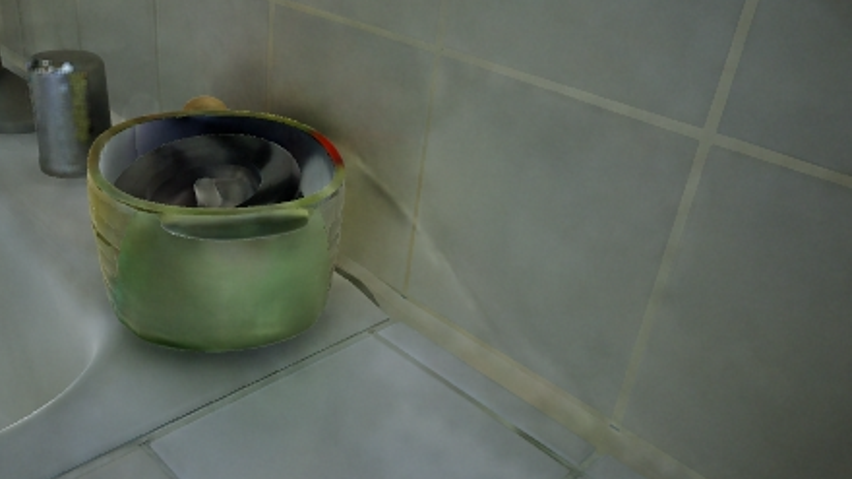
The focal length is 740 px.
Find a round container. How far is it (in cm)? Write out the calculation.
Location: (194, 289)
Endpoints: (91, 223), (340, 223)
Span in the image = 340 - 91 = 249 px
Real span ~ 9.5 cm
Depth = focal length * real span / span in the image = 740 * 9.5 / 249 = 28.2 cm
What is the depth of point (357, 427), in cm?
27.2
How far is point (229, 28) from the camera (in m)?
0.388
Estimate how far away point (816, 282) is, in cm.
21.0
